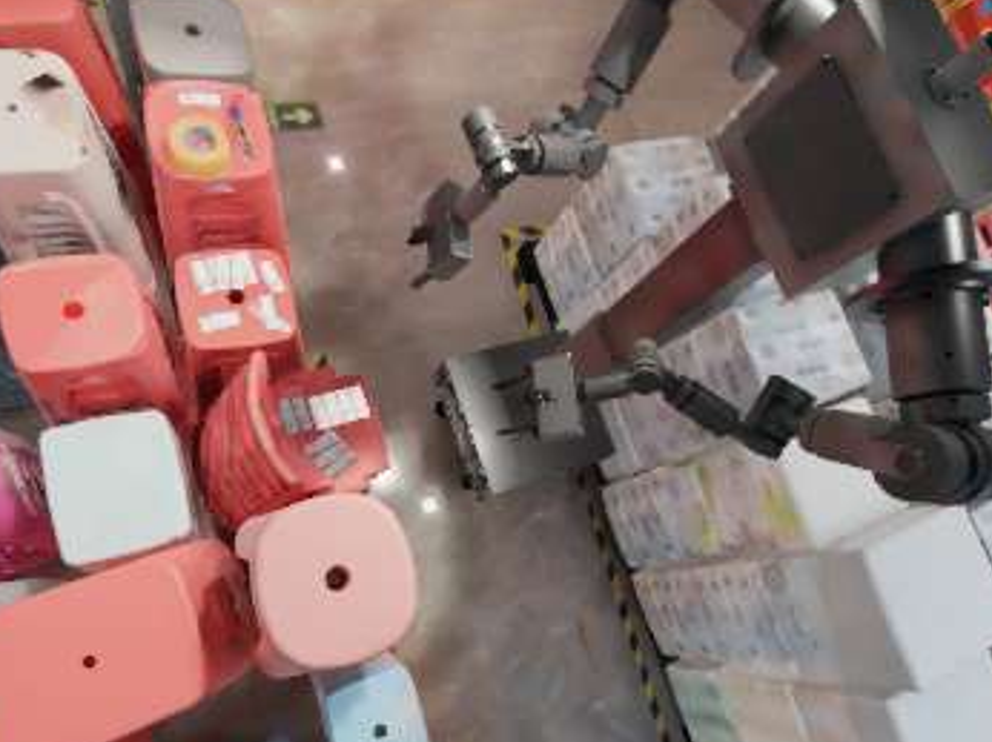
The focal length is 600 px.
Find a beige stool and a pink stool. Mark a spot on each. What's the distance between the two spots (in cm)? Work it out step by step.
Beige stool: at (10, 141), depth ≈ 124.5 cm
Pink stool: at (296, 557), depth ≈ 91.0 cm
Offset across the image ≈ 106.3 cm
Depth offset = 124.5 − 91.0 = 33.5 cm
Straight-line distance = √(offset across the image² + depth offset²) = √(106.3² + 33.5²) = 111.5 cm
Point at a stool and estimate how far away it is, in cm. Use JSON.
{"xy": [67, 353], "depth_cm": 134.6}
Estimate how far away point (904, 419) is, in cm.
84.8
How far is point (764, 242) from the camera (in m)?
1.046
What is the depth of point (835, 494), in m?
1.708
